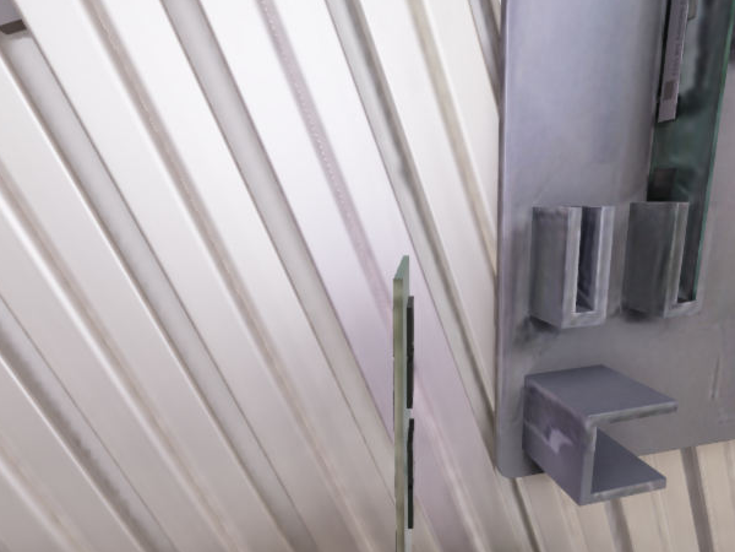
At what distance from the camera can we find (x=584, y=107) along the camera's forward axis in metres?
0.158

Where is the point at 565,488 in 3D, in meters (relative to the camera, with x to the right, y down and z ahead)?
(0.062, 0.067, 0.142)

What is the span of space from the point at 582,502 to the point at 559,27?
0.141 m

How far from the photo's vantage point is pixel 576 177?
0.527 feet

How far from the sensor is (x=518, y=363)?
6.55 inches

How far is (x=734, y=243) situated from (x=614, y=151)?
0.063m

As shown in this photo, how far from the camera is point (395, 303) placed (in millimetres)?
73

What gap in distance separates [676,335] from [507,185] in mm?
90

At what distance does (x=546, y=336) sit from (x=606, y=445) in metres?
0.045

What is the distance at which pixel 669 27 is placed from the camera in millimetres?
155

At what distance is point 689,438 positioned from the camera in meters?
0.183

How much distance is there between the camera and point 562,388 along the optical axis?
15.2 centimetres

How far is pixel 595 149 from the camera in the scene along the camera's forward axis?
0.526ft

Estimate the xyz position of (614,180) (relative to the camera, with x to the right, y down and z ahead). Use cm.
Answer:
(8.3, -3.0, 16.3)

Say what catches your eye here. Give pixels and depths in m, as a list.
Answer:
- green memory module (702,9): 0.143 m
